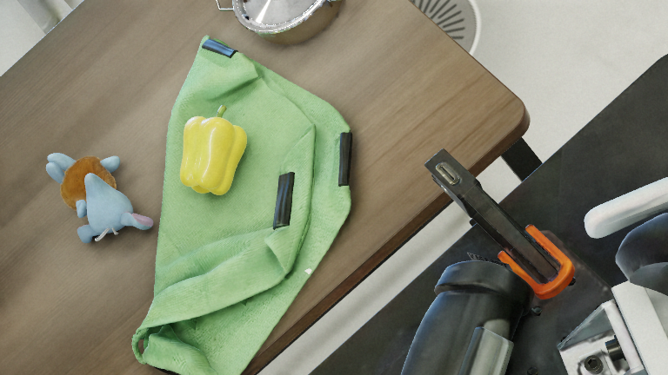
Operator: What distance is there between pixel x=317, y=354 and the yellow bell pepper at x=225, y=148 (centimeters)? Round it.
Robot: 79 centimeters
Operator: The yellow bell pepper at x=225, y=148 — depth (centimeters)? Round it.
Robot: 79 centimeters
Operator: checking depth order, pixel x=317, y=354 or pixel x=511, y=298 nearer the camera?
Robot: pixel x=511, y=298
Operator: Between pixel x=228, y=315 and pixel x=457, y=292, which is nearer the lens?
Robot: pixel x=457, y=292
